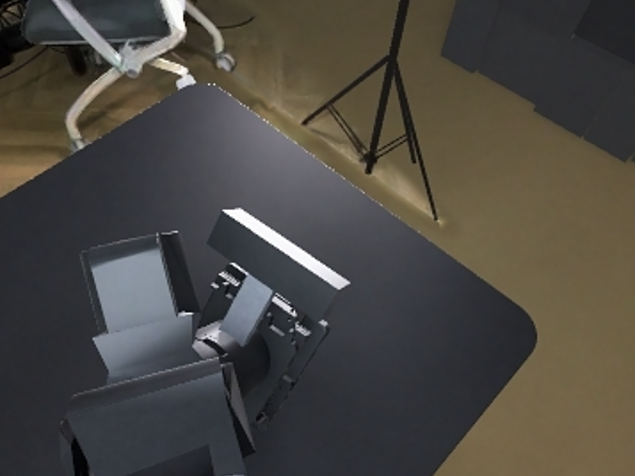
Which is at a greater distance from the camera, the spot at column 281, row 270 or the spot at column 141, row 404? Answer: The spot at column 281, row 270.
Which is at a greater distance from the camera, the spot at column 217, row 144 or the spot at column 160, row 475? Answer: The spot at column 217, row 144.
Which is at a greater distance from the camera, the spot at column 171, row 459 or the spot at column 465, row 404? Answer: The spot at column 465, row 404.
How far away from the viewer does the spot at column 458, row 308 sit? Roughly is fine. Answer: 70 centimetres.
Measure the straight-line distance from the spot at column 465, row 404 to the spot at column 458, row 308. Roughly is fine. Answer: 13 centimetres.
What's the straight distance from the spot at column 217, row 144 over to the spot at column 171, row 459? Roughly is fine. Answer: 69 centimetres.
